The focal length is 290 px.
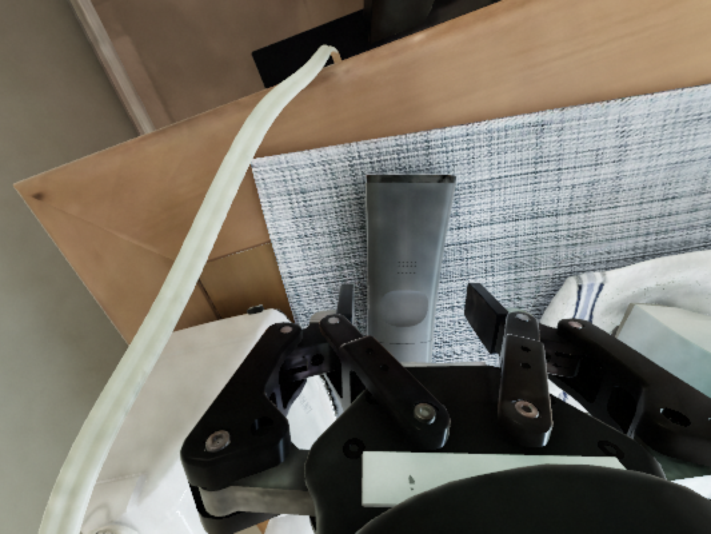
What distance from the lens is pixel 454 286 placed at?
0.687 feet

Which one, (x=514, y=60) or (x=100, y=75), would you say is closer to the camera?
(x=514, y=60)

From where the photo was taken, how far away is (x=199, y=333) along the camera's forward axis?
18.3cm

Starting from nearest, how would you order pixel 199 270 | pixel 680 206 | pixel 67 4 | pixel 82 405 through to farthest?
pixel 199 270, pixel 680 206, pixel 82 405, pixel 67 4

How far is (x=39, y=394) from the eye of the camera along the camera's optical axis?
39.9cm

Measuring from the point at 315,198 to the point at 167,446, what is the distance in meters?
0.146

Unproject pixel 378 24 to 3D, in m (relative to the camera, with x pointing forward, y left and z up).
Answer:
(0.502, -0.042, 0.422)

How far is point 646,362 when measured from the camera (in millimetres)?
89

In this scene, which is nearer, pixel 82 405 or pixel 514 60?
pixel 514 60

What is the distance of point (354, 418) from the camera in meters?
0.075

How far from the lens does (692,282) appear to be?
18.1cm

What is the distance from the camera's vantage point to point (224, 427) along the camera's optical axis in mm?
72

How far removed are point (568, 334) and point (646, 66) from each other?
173 millimetres

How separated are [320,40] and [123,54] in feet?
1.584

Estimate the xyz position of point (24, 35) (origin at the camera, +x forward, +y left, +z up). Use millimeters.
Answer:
(517, 557, 392)

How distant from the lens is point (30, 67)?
0.510 metres

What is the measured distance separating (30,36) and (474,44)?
773 mm
